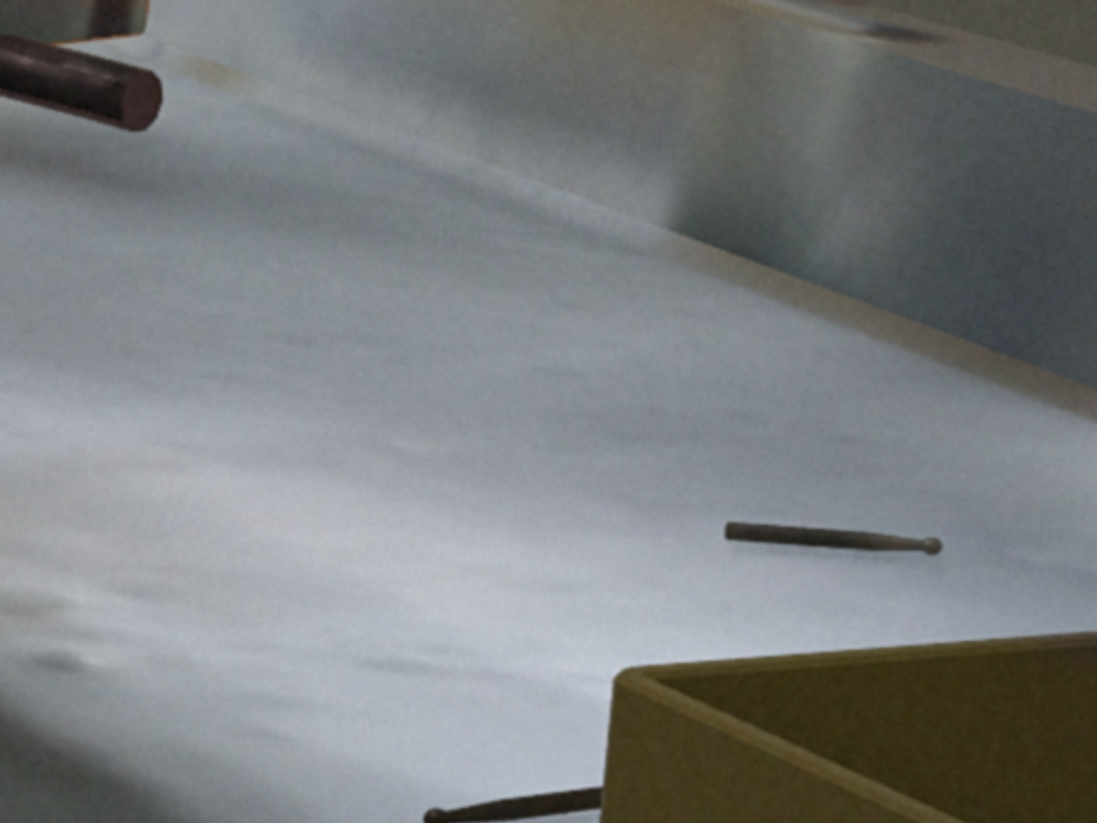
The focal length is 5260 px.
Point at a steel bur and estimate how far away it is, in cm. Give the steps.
Location: (847, 538)
Opposite edges: (724, 530), (943, 547)
Apparent size = sqrt((943 - 724)**2 + (547 - 530)**2) = 220 px
Actual size ~ 2.3 cm
Distance from the camera = focal length * actual size / apparent size = 5260 * 2.3 / 220 = 55.0 cm
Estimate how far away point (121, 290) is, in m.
0.66
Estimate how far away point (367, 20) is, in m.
0.79
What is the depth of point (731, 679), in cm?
38.5
